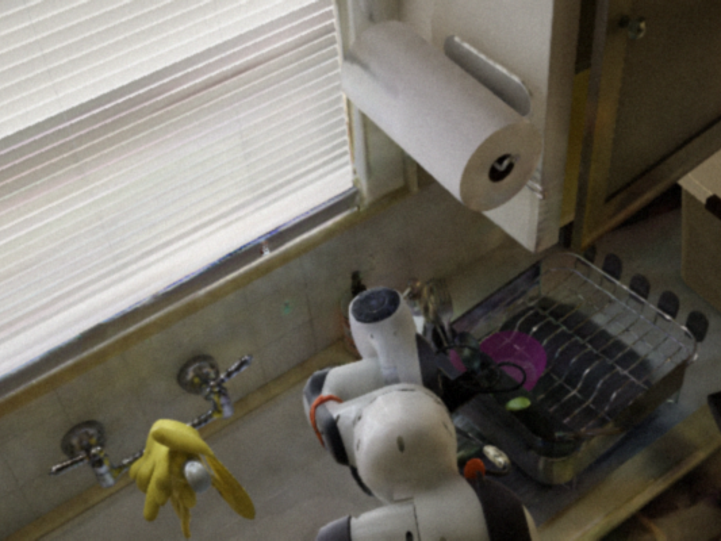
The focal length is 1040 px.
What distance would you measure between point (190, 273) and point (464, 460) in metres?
0.521

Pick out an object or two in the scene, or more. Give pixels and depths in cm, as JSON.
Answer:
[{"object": "paper towel roll", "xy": [445, 106], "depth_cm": 130.6}, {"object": "yellow gloves", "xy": [156, 468], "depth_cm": 152.3}, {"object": "dish rack", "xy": [564, 474], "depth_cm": 156.3}, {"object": "cabinet door", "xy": [645, 92], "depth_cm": 142.1}]

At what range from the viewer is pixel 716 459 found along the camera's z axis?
1769 mm

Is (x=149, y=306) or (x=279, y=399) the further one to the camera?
(x=279, y=399)

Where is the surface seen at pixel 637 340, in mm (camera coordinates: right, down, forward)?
(475, 119, 1765)

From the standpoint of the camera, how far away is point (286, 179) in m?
1.594

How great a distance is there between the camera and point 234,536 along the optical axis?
1832mm

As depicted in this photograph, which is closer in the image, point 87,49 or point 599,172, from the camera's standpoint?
point 87,49

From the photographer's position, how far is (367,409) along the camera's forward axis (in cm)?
109.3

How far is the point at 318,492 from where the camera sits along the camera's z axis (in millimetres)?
1878

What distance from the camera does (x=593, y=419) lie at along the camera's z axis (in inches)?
65.36

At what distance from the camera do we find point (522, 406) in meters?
1.575

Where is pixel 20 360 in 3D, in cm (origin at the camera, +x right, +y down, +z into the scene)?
(-48.5, 12.8, 148.8)

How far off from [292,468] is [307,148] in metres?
0.641

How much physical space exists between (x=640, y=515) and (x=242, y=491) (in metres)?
0.662

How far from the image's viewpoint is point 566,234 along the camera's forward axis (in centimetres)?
199.1

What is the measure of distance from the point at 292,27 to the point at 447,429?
2.154 feet

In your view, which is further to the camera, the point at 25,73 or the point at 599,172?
the point at 599,172
